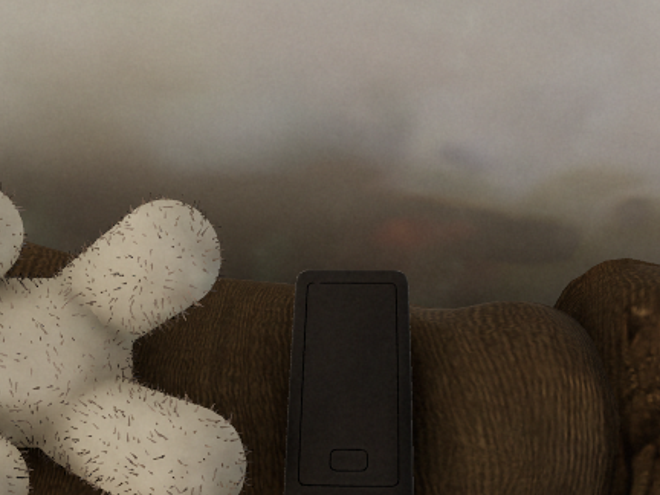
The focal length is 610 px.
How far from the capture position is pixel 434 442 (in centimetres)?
20.6

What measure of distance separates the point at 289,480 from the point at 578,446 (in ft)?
0.36

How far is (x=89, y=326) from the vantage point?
0.18m

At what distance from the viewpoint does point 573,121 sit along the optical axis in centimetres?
32.8

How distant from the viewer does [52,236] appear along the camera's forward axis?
0.43 meters

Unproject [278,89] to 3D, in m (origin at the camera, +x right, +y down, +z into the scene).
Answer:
(-0.028, -0.086, 0.323)

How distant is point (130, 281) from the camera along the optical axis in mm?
177

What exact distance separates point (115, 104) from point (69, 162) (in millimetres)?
64

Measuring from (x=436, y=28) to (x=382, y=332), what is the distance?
16.3cm

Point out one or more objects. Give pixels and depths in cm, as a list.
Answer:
- remote (327,494): 18.4 cm
- white teddy bear (60,367): 17.2 cm

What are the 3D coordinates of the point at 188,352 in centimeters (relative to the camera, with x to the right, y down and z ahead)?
(-5.6, 4.1, 23.5)

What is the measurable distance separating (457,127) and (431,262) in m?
0.13

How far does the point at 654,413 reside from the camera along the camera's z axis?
0.22 meters

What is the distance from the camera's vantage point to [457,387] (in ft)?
0.70

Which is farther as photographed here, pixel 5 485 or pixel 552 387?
pixel 552 387

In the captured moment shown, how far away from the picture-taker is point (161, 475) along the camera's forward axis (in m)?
0.15
